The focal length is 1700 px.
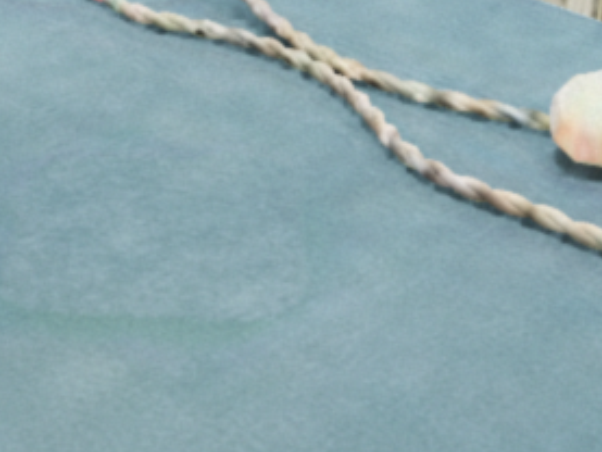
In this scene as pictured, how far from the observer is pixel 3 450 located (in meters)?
0.382

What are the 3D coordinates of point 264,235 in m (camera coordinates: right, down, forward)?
(-0.010, 0.003, 0.479)

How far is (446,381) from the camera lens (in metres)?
0.420

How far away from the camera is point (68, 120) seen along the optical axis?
0.538 meters

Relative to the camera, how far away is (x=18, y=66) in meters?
0.573

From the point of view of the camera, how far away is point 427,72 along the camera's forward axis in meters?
0.594

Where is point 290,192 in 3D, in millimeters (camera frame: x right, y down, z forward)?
(-3, -10, 504)

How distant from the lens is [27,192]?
492 millimetres

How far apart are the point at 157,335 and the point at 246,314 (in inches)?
1.01

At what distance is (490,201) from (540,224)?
1.7cm

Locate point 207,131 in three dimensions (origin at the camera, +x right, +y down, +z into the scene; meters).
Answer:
(-0.030, -0.030, 0.538)

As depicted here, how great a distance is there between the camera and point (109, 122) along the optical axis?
538mm

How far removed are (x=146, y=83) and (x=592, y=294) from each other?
18.0cm

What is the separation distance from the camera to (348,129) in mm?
547

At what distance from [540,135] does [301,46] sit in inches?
3.79

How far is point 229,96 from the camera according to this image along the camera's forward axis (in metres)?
0.563
